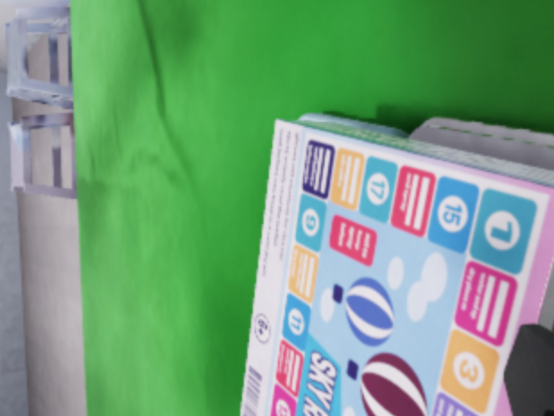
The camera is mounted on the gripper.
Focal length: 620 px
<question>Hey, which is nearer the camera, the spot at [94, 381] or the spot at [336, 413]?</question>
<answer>The spot at [336, 413]</answer>
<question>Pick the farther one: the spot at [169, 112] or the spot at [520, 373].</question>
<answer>The spot at [169, 112]</answer>
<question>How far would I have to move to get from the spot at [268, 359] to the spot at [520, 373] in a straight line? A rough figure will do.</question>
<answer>About 6 inches</answer>
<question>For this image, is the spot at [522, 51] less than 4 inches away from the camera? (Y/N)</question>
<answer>N</answer>
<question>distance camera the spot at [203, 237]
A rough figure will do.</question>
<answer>About 16 inches</answer>
